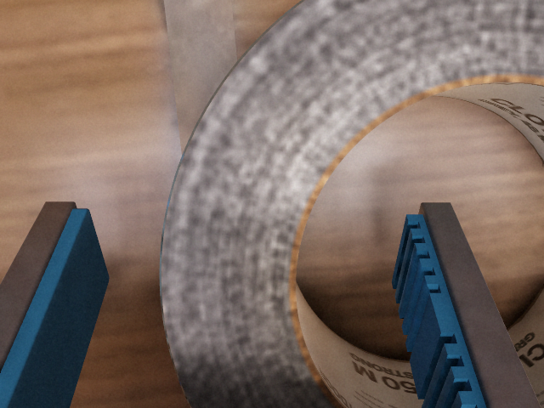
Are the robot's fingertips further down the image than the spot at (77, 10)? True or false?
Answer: true
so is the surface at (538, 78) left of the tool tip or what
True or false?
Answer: false
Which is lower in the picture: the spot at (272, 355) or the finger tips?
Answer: the spot at (272, 355)
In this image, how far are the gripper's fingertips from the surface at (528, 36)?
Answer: about 67 mm
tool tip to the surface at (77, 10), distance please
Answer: about 83 mm
